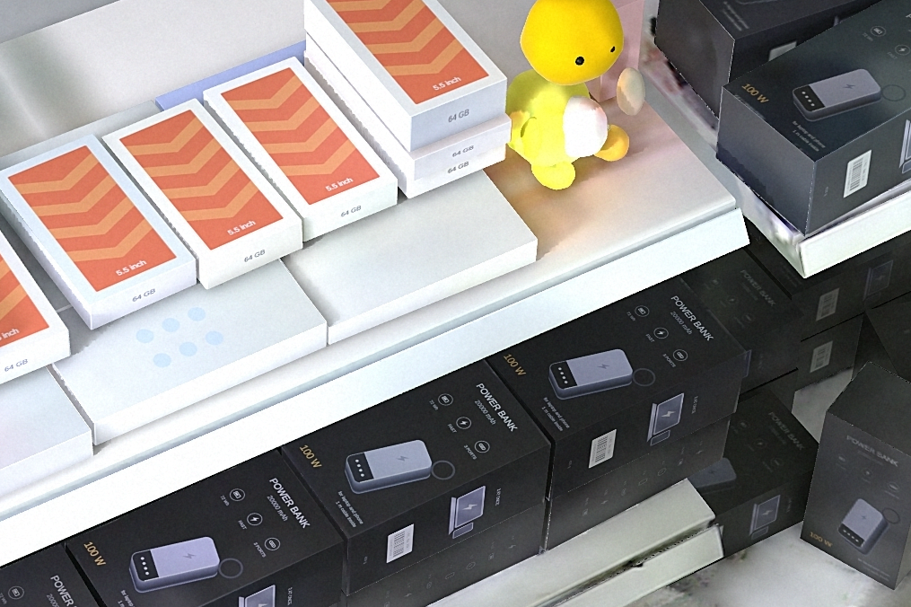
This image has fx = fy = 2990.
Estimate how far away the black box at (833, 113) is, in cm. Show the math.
Actual span ≈ 12.5 cm
Edges: (797, 45), (878, 195)
Span in the image = √((878 − 797)² + (195 − 45)²) = 170 px
Distance = focal length × actual span / span in the image = 2990 × 12.5 / 170 = 219.9 cm
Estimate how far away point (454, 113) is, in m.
2.093
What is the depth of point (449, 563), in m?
2.320
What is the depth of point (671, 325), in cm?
234.9
